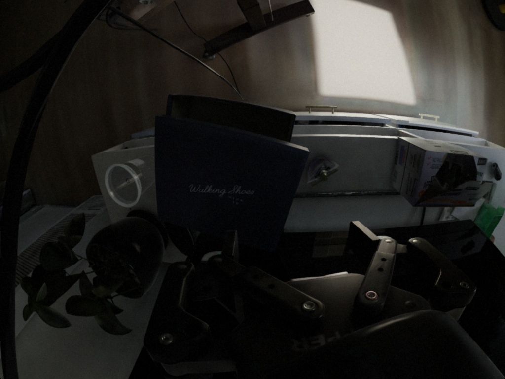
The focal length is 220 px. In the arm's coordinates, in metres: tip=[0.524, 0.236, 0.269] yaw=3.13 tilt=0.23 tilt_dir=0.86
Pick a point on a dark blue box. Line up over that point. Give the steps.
Dark blue box: pixel (249, 189)
Going straight down, the gripper lands at: (287, 153)
Offset right in the picture ≈ -0.078 m
Offset up in the picture ≈ -0.079 m
Picture right, in the arm's axes = (cos(yaw), sin(yaw)) = (cos(3.13), sin(3.13)) = (-1.000, 0.012)
Picture up, in the arm's axes = (-sin(yaw), cos(yaw)) = (-0.012, -1.000)
Move = offset right · picture right + offset up · picture up = -0.078 · (-1.000, 0.012) + (-0.079) · (-0.012, -1.000) = (0.079, 0.078) m
Target = tip + move = (0.524, 0.236) + (0.079, 0.078) = (0.603, 0.314) m
Length of the move = √(0.079² + 0.078²) = 0.111 m
Already lined up (within 0.02 m)? 0.111 ≥ 0.02, so no
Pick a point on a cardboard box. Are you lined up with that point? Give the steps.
Cardboard box: pixel (414, 167)
Going straight down, the gripper lands at: (287, 153)
Offset right in the picture ≈ 0.303 m
Offset up in the picture ≈ -0.035 m
Picture right, in the arm's axes = (cos(yaw), sin(yaw)) = (cos(3.13), sin(3.13)) = (-1.000, 0.012)
Picture up, in the arm's axes = (-sin(yaw), cos(yaw)) = (-0.012, -1.000)
Move = offset right · picture right + offset up · picture up = 0.303 · (-1.000, 0.012) + (-0.035) · (-0.012, -1.000) = (-0.303, 0.039) m
Target = tip + move = (0.524, 0.236) + (-0.303, 0.039) = (0.221, 0.275) m
Length of the move = √((-0.303)² + 0.039²) = 0.305 m
Lined up (within 0.02 m)? 0.305 ≥ 0.02, so no
